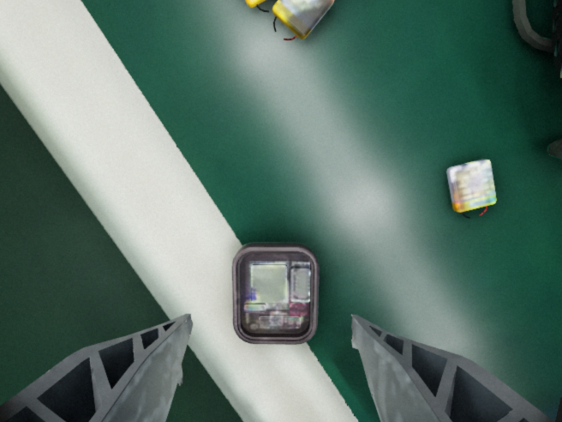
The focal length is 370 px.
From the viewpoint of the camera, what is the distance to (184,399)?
183 mm

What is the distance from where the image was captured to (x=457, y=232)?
160mm

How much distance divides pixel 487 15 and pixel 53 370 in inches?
7.00

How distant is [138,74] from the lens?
147 mm

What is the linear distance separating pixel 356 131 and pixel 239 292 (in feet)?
0.266

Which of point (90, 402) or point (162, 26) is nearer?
point (90, 402)

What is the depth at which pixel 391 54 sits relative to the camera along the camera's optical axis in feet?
0.485

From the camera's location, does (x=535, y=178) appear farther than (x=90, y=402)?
Yes

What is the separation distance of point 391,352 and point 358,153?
8.9 centimetres

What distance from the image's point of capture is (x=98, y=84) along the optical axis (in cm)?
14.7

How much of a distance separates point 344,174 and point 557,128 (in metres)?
0.085

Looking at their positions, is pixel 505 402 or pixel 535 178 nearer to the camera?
pixel 505 402

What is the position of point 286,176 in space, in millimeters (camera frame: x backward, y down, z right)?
(-155, -14, 2)

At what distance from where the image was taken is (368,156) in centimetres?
15.4

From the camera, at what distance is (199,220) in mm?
157

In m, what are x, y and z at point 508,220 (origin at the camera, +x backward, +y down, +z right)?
(-0.160, 0.004, 0.094)

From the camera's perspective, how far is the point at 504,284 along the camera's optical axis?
16.5 centimetres
